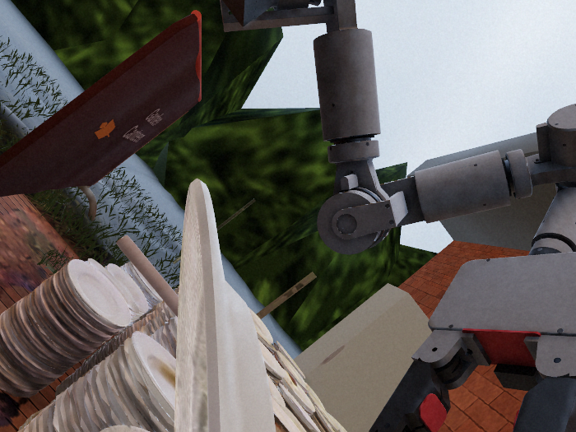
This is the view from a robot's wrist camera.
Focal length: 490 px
From the viewpoint of this photo, the spot at pixel (x=53, y=358) is 116 cm away.
The estimated distance from the long thin rod @ (x=152, y=280) to the dark red panel @ (x=99, y=126) is 75 cm.
The spot at pixel (x=167, y=76) and the spot at pixel (x=39, y=371) are 91 cm apart.
Taking depth into account, the spot at pixel (x=58, y=327) and the spot at pixel (x=146, y=308) are 63 cm apart.
The distance from the camera to the spot at pixel (x=148, y=104) is 175 cm.
The distance from the camera to the long thin rod @ (x=152, y=280) exceeds that to the spot at pixel (x=327, y=86) by 31 cm.
